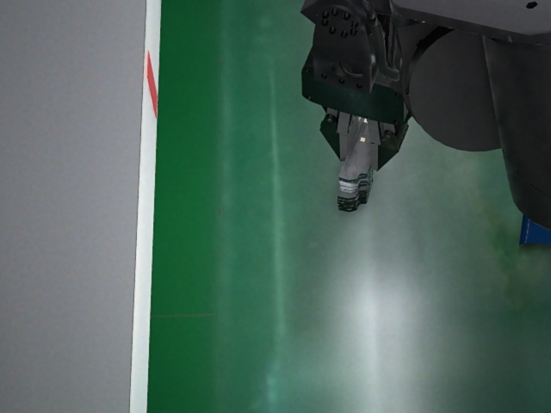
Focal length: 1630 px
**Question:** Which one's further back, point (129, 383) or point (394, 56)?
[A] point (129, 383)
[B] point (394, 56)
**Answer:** [B] point (394, 56)

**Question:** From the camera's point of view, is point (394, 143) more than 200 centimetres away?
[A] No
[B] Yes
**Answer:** [A] No

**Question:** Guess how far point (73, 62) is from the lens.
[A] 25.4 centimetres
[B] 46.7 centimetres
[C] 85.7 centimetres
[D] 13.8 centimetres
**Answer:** [C] 85.7 centimetres

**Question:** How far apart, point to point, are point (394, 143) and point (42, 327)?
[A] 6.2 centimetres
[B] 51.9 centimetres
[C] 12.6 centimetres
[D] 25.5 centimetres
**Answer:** [B] 51.9 centimetres

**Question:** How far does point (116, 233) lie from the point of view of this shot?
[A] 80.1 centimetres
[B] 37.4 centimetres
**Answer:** [A] 80.1 centimetres

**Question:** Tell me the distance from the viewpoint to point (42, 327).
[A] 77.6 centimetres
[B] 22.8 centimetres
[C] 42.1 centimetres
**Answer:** [A] 77.6 centimetres

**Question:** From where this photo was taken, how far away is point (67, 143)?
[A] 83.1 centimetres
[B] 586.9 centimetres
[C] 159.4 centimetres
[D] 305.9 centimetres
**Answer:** [A] 83.1 centimetres

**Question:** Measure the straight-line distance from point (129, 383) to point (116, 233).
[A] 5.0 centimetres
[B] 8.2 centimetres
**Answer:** [B] 8.2 centimetres

